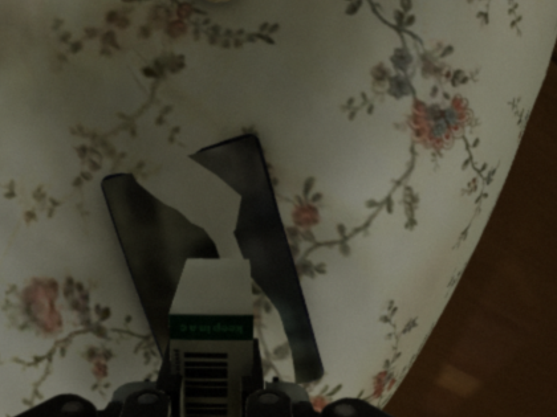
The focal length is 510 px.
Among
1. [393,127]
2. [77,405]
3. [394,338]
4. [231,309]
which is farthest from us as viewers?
[394,338]

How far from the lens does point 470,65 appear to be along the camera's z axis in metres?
0.275

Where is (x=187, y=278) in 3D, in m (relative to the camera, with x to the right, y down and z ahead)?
(-0.029, 0.023, 0.163)

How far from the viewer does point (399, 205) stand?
280mm

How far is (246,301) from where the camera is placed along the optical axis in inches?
5.72

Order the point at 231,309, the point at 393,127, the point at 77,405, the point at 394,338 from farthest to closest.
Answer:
the point at 394,338
the point at 393,127
the point at 231,309
the point at 77,405

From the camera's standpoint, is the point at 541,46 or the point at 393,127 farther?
the point at 541,46

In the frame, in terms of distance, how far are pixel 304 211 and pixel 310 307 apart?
0.177 ft

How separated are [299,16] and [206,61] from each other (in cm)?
5.5

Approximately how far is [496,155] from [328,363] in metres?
0.163

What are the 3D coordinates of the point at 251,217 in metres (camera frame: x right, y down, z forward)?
(-0.014, 0.005, 0.262)

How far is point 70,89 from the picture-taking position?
24.5cm

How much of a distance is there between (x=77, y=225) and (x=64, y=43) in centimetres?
9.9

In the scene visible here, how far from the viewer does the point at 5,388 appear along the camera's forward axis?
270 millimetres

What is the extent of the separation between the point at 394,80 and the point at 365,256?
0.097 m

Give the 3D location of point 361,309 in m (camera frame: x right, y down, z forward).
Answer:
(0.047, 0.057, 0.284)

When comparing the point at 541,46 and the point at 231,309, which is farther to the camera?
the point at 541,46

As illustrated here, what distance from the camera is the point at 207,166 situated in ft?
0.835

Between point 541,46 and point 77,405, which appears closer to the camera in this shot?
point 77,405

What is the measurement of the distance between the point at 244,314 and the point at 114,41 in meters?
0.175

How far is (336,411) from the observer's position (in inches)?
4.63

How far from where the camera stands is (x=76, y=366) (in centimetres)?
27.4

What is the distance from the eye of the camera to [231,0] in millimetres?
250
